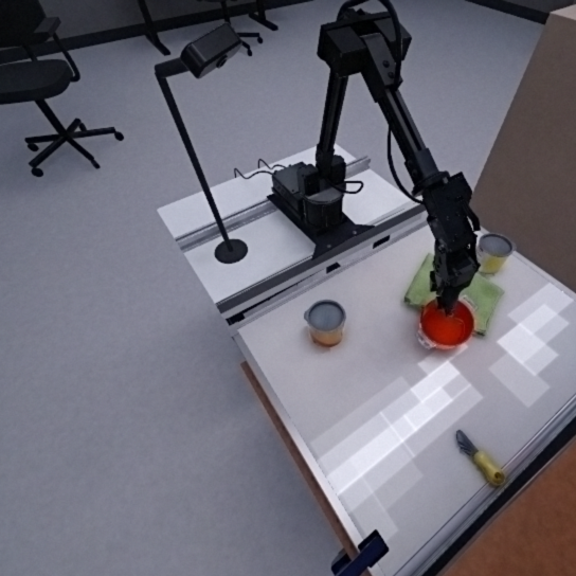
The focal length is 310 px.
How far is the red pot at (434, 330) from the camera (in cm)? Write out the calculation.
Actual size ≈ 9.3 cm
Edges: (419, 326), (474, 319)
Apparent size = sqrt((474 - 419)^2 + (326 - 319)^2) = 55 px
Depth = focal length * actual size / apparent size = 310 * 9.3 / 55 = 52.4 cm
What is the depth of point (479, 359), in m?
0.55
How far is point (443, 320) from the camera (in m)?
0.57
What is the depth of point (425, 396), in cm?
50.9
